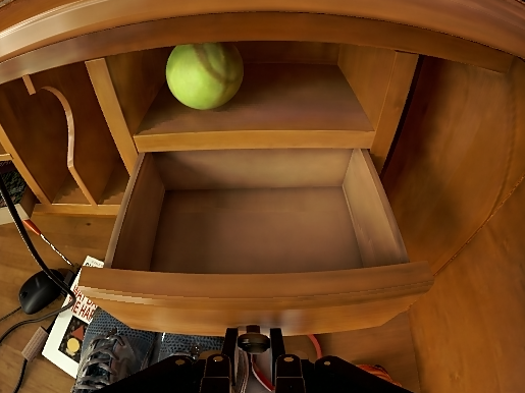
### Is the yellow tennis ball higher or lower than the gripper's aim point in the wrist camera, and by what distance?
Up by 17.1 centimeters.

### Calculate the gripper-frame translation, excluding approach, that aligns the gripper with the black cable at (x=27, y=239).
Left by 18.7 centimeters; up by 5.7 centimeters.

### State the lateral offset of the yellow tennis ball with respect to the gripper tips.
Left by 3.7 centimeters.

